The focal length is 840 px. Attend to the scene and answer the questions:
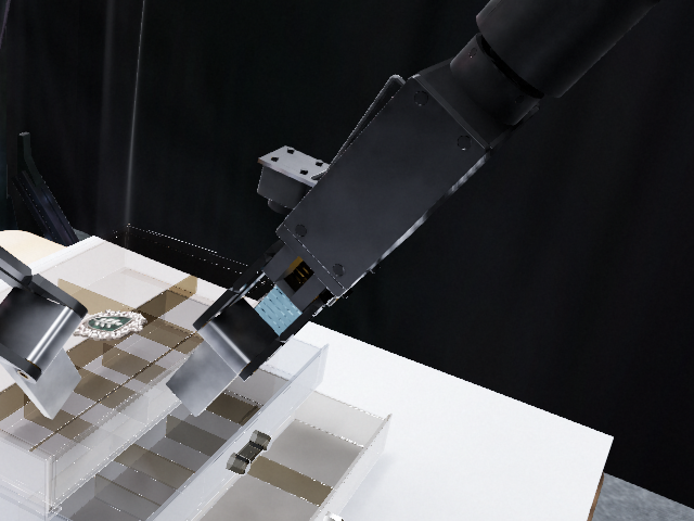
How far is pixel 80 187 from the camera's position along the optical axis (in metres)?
1.988

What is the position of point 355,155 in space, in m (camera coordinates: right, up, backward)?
(0.003, 0.041, -0.332)

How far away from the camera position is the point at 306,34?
1473 millimetres

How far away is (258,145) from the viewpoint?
5.197ft

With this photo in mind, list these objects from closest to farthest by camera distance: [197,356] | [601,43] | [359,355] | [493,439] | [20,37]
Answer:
[601,43], [197,356], [493,439], [359,355], [20,37]

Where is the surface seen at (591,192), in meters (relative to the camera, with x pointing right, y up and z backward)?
(0.416, 0.115, -1.445)

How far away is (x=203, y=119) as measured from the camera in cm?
164.7

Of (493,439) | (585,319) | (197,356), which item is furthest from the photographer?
(585,319)

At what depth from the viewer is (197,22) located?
1601 mm

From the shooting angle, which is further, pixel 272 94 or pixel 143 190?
pixel 143 190

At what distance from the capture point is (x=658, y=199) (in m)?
1.427

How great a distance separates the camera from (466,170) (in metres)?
0.316

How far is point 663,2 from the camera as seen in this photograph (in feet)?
4.264

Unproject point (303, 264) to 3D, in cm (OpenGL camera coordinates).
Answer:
(-2.0, -0.2, -38.0)

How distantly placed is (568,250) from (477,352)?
272mm

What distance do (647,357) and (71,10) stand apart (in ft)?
4.420

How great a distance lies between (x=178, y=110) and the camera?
66.10 inches

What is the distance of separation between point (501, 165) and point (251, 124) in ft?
1.547

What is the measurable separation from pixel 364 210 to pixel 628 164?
1.162 metres

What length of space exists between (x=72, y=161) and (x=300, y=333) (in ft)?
4.586

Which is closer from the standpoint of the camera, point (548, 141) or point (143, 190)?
point (548, 141)

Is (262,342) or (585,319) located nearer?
(262,342)

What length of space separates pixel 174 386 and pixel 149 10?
135.5 cm
